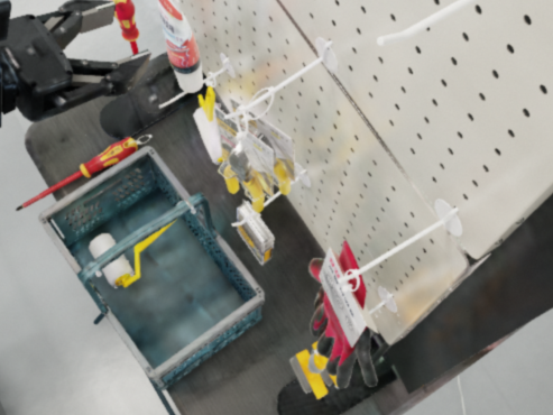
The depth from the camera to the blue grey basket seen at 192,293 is 1307 mm.
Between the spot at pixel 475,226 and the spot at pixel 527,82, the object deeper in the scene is the spot at pixel 475,226.
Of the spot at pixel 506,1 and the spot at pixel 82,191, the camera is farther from the spot at pixel 82,191.
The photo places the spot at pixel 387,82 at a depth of 608 mm.
